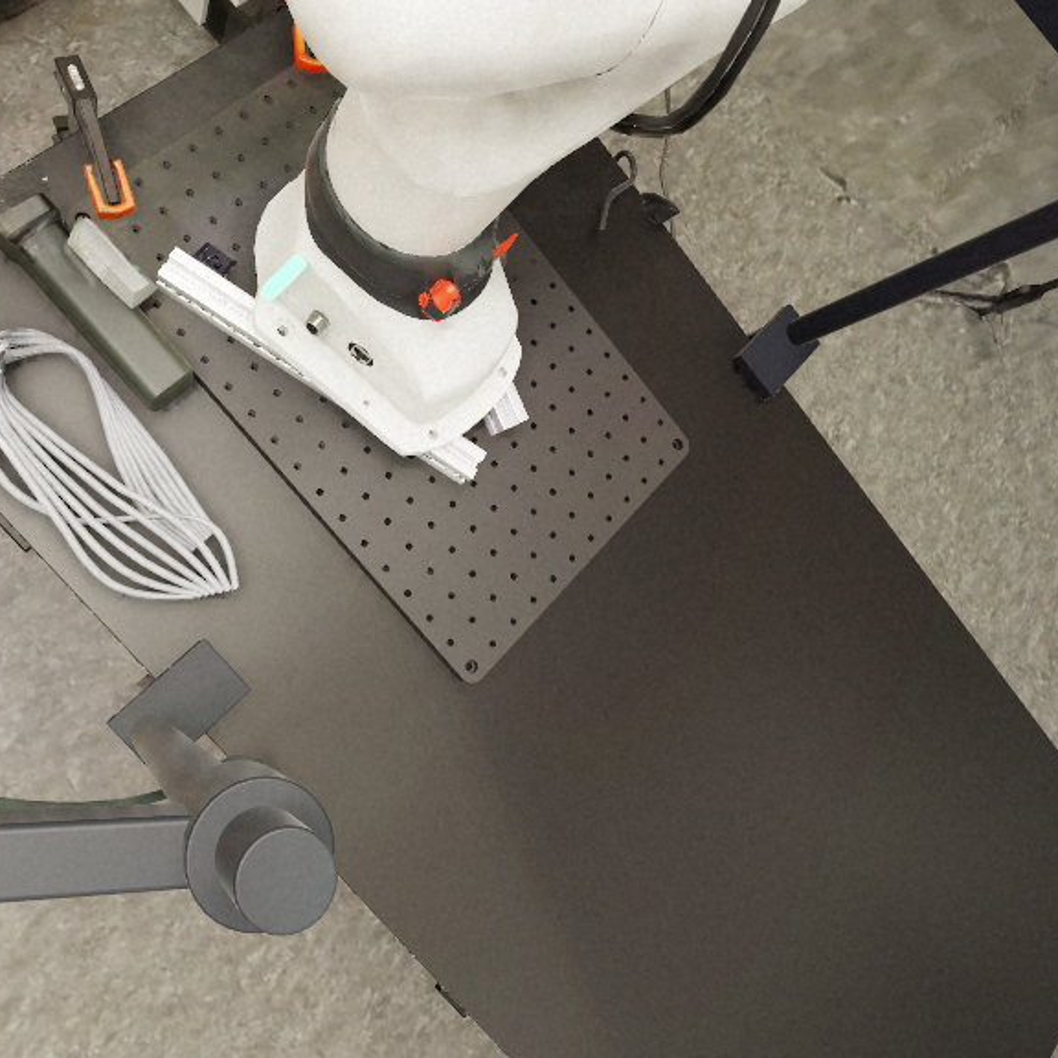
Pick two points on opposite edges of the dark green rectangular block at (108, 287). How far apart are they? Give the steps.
Actual size ≈ 6.1 cm
Edges: (70, 323), (134, 264)
Size in pixels = √((134 - 70)² + (323 - 264)²) = 87 px
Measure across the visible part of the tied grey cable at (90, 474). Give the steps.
Actual size ≈ 9.2 cm
Edges: (43, 514), (146, 429)
Size in pixels = √((146 - 43)² + (514 - 429)²) = 134 px
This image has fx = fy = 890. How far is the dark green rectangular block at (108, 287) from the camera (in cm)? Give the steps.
Depth = focal length × actual size / size in pixels = 890 × 6.1 / 87 = 62.4 cm
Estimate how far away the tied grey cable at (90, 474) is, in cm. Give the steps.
Depth = focal length × actual size / size in pixels = 890 × 9.2 / 134 = 61.1 cm
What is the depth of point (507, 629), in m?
0.70
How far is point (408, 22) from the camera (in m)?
0.30
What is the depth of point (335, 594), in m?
0.67
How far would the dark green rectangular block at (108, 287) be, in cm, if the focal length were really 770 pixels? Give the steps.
Depth = focal length × actual size / size in pixels = 770 × 6.1 / 87 = 54.0 cm
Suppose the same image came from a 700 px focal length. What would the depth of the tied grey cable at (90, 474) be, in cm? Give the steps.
Depth = focal length × actual size / size in pixels = 700 × 9.2 / 134 = 48.1 cm
